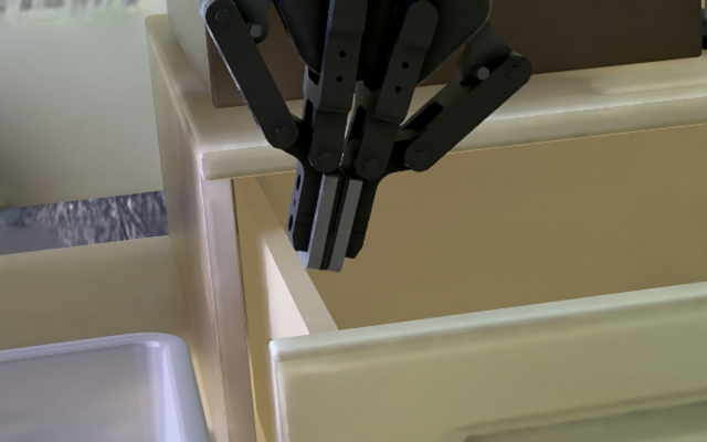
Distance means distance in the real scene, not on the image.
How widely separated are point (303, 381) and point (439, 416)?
0.158 feet

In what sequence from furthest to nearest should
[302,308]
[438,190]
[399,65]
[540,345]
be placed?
[438,190]
[302,308]
[399,65]
[540,345]

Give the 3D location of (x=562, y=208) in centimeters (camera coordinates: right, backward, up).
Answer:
(13.4, -89.8, 0.8)

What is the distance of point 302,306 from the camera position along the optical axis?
607 millimetres

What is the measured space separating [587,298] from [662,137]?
43.8cm

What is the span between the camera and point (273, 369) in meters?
0.463

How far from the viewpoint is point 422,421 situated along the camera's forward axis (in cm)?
46.7

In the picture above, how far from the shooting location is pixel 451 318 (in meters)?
0.475

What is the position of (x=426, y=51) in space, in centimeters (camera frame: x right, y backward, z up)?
(2.6, -50.6, 6.1)

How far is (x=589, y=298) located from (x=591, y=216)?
42.6 cm

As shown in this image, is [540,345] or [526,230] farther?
[526,230]

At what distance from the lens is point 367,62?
0.509 m

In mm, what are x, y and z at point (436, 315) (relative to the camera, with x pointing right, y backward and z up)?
(53, -900, -61)

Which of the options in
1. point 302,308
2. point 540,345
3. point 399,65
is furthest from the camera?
point 302,308

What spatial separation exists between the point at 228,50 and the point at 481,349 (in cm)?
13.8

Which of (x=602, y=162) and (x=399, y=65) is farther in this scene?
(x=602, y=162)

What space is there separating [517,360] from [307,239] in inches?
3.99

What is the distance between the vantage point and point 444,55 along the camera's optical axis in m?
0.515

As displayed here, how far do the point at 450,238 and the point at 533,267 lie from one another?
0.196 feet

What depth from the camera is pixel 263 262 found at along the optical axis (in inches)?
28.95

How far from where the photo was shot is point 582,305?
47.8cm

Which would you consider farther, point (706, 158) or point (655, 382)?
point (706, 158)

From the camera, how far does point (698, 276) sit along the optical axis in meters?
0.928
